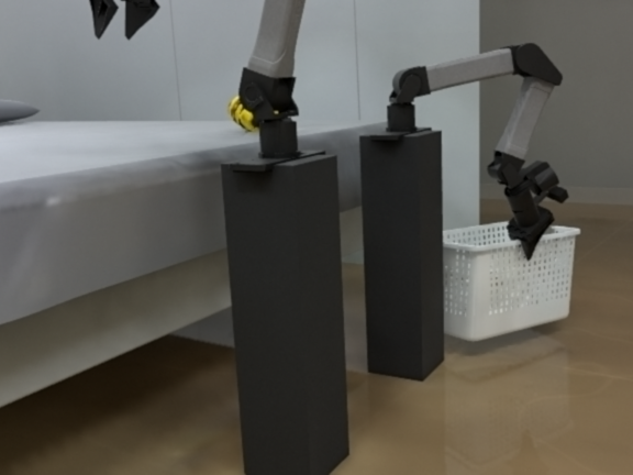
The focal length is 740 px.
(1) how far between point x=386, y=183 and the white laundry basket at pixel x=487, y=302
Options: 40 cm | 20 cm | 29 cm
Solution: 40 cm
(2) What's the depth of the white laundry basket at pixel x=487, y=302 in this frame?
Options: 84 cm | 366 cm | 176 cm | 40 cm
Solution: 176 cm
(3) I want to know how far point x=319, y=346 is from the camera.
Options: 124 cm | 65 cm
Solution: 124 cm
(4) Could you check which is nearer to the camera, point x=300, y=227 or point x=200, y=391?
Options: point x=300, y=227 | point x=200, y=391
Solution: point x=300, y=227
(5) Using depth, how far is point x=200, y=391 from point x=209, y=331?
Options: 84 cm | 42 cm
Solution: 42 cm
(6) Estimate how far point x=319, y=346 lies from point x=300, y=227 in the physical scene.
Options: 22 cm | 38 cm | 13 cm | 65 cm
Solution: 22 cm
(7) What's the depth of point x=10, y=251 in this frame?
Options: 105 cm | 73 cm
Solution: 105 cm
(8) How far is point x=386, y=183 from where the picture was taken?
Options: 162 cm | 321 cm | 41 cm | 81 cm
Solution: 162 cm
